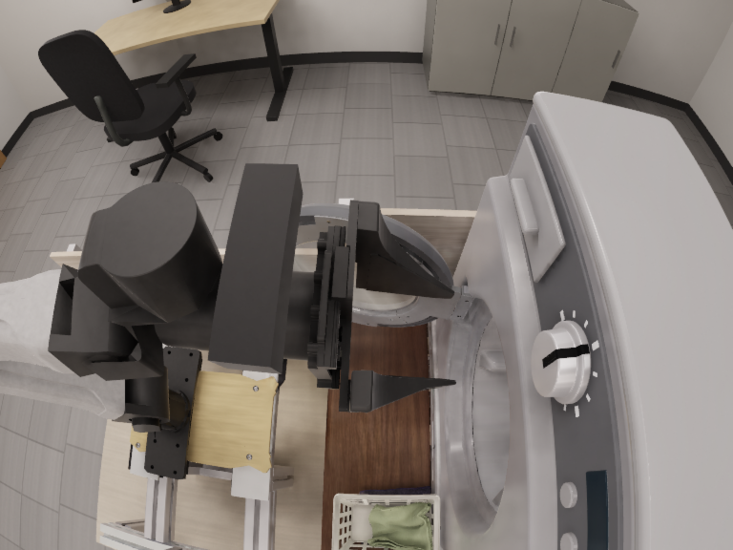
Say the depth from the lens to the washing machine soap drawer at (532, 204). 0.240 m
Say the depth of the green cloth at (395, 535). 0.452 m
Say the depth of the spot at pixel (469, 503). 0.381 m
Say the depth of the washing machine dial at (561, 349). 0.174 m
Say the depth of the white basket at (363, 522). 0.477 m
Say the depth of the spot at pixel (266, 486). 0.446 m
